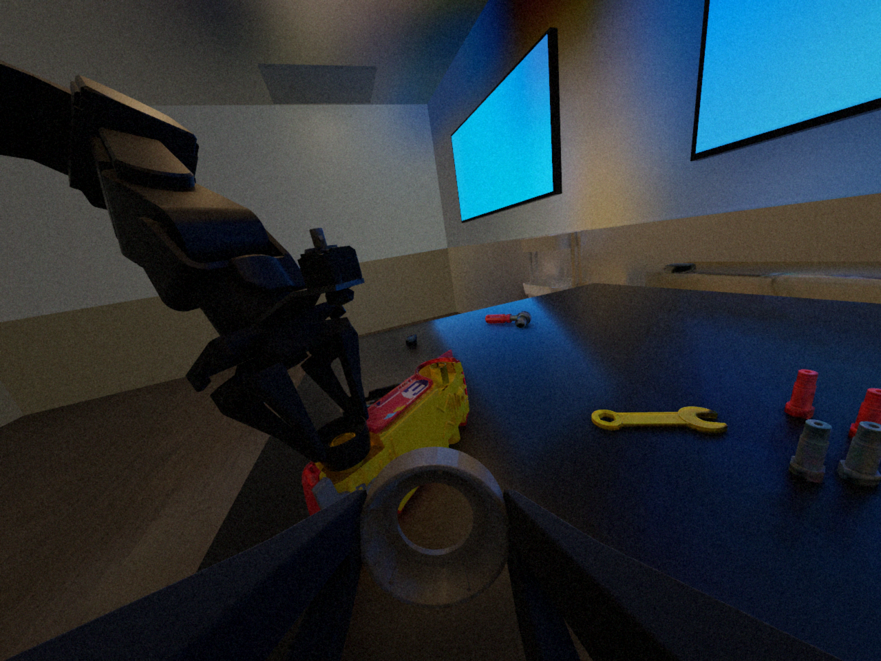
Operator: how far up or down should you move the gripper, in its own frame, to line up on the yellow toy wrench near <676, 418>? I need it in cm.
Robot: 7.7 centimeters down
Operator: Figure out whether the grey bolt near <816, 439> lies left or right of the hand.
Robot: Right
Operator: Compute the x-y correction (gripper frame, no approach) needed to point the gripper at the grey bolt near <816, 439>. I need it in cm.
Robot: 31.7 centimeters to the right; 5.5 centimeters down
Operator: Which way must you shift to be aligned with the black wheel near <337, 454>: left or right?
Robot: Left
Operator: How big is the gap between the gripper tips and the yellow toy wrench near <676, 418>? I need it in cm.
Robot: 38.9 centimeters
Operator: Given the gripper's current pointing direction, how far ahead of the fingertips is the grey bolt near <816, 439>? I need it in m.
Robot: 0.156 meters
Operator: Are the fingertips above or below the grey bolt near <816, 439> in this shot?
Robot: Below
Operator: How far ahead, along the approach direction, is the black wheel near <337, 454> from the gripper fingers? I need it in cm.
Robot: 12.6 centimeters
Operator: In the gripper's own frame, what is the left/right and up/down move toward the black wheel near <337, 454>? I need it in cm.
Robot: 7.4 centimeters to the left; 5.2 centimeters down
